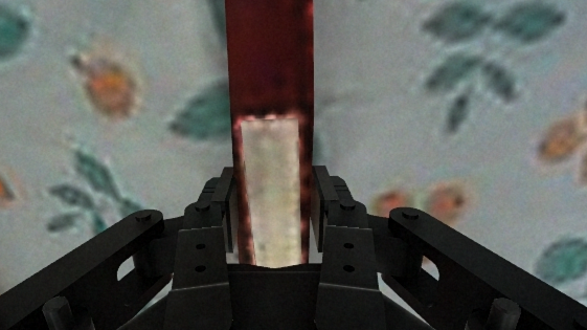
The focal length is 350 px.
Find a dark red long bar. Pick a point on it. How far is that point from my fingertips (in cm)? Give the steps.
Where the fingertips would meet: at (275, 191), depth ~ 15.5 cm
Dark red long bar: at (265, 47), depth ~ 12.1 cm
Ahead = object depth - fingertip depth = 12.1 - 15.5 = -3.4 cm
Right of the fingertips ~ -0.5 cm
Down from the fingertips ~ -5.1 cm
Straight-line distance = sqrt(ahead**2 + right**2 + down**2) = sqrt((-3.4)**2 + (-0.5)**2 + (-5.1)**2) = 6.1 cm
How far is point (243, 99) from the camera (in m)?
0.129
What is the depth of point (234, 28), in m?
0.119
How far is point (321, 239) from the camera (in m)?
0.128
